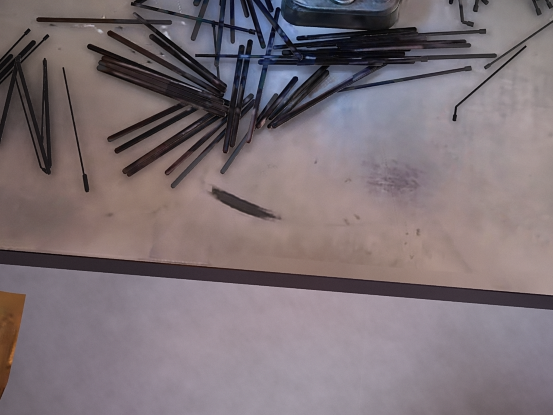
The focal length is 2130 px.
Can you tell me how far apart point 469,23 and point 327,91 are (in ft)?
0.42

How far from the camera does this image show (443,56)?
163.5cm

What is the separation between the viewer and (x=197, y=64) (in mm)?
1624

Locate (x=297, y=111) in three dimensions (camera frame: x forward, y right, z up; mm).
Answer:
(1603, 15, 72)

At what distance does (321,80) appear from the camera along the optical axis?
1.62 metres

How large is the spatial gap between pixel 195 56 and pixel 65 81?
0.331 ft

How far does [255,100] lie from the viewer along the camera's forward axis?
1609 millimetres

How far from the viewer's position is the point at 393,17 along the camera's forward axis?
1634 millimetres

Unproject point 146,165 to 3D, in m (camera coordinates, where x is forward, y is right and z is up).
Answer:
(1.595, -0.097, 0.031)

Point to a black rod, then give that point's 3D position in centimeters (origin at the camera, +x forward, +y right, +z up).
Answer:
[17, 66], at (161.2, -19.6, 10.7)

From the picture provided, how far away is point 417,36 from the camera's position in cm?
164.0

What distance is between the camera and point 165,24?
1.64 m

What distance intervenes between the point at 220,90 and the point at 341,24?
108 mm

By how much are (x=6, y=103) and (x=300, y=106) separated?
221 mm

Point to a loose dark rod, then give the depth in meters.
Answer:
(348,82), 1.617 meters

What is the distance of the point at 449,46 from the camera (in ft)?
5.36
